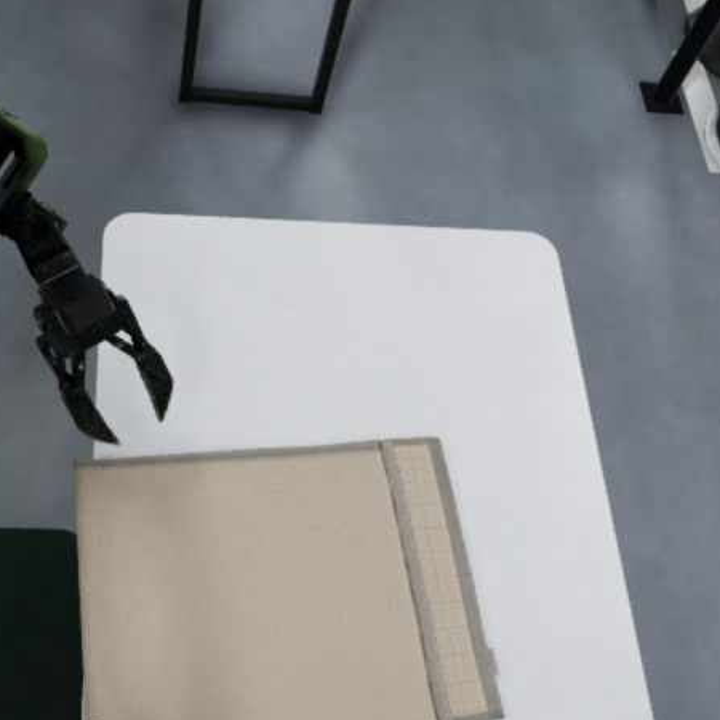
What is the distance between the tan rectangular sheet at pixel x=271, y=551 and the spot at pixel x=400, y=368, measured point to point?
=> Straight line: 0.29 meters.
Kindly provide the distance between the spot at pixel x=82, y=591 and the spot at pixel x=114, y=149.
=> It comes to 1.51 meters.
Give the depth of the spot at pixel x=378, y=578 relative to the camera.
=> I'd estimate 1.25 meters.
